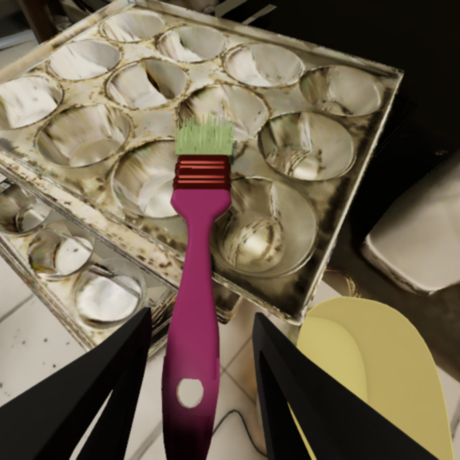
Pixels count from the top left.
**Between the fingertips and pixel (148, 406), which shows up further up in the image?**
the fingertips

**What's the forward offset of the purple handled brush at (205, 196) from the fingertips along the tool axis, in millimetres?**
65 millimetres

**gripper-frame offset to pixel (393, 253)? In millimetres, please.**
259 millimetres to the right, then 89 millimetres down, then 224 millimetres forward

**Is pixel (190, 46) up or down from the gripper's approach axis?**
up

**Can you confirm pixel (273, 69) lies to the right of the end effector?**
yes

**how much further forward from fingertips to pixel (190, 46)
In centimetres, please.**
27.8 centimetres

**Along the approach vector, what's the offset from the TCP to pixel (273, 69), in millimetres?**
240 millimetres

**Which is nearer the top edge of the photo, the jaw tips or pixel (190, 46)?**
pixel (190, 46)

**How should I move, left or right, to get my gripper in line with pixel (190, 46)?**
left

